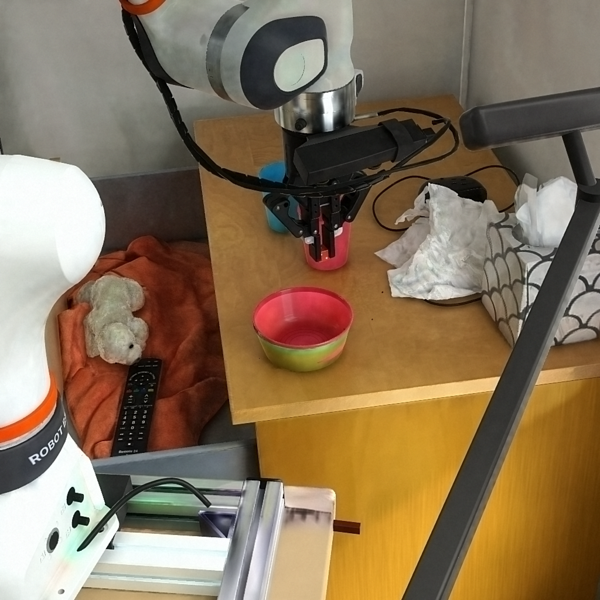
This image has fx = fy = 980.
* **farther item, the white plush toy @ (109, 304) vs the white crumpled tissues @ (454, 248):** The white plush toy.
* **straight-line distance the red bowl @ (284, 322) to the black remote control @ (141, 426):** 1 foot.
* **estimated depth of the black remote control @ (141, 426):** 5 feet.
